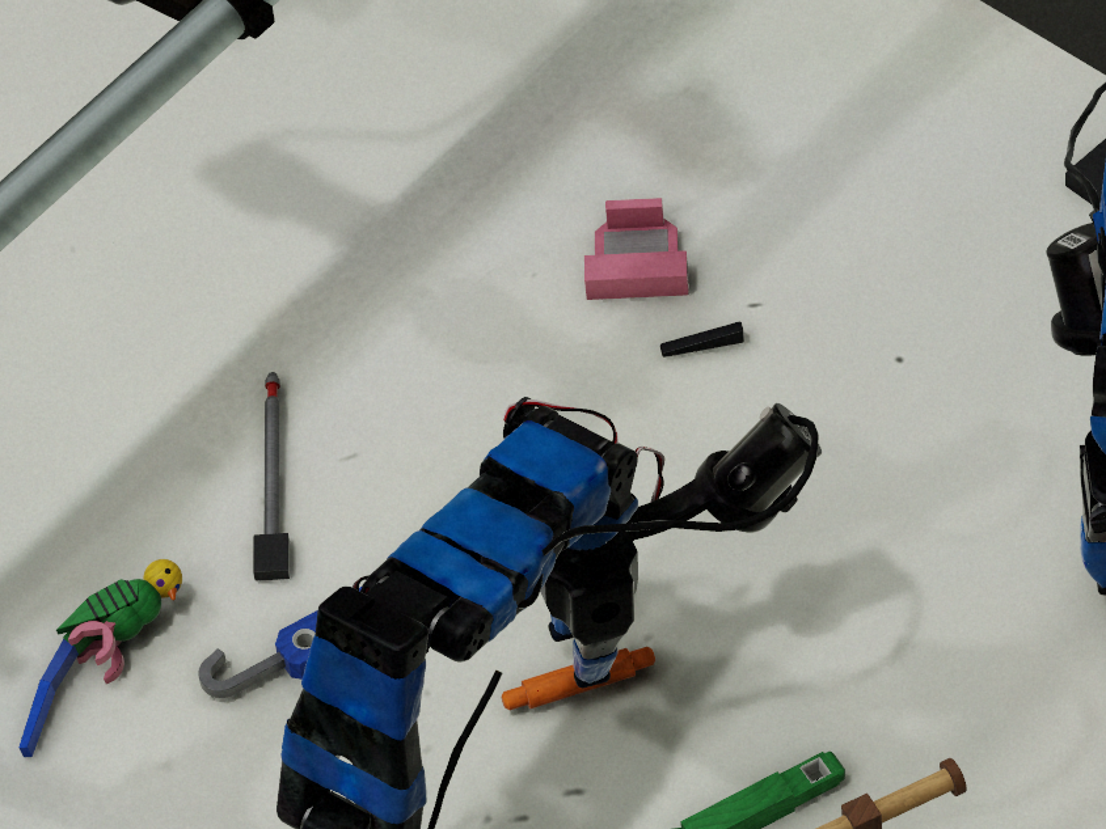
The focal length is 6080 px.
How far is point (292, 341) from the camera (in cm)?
320.3
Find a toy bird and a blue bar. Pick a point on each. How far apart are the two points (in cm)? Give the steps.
Toy bird: at (109, 629), depth: about 306.8 cm
Blue bar: at (294, 664), depth: about 306.9 cm
Offset in the image plane: about 9.5 cm
Depth offset = 306.9 - 306.8 = 0.1 cm
Distance = sqrt(offset in the image plane^2 + depth offset^2) = sqrt(9.5^2 + 0.1^2) = 9.5 cm
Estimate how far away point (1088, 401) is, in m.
3.16
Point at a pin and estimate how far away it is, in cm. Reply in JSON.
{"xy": [278, 553], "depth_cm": 311.5}
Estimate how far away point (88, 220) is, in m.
3.26
